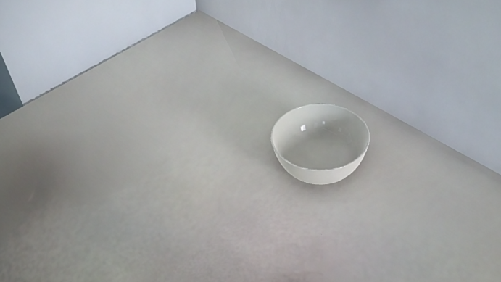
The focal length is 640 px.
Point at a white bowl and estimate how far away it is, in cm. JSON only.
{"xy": [329, 137], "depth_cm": 83.6}
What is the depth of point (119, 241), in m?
0.749
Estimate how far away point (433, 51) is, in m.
0.779
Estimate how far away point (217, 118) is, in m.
0.896
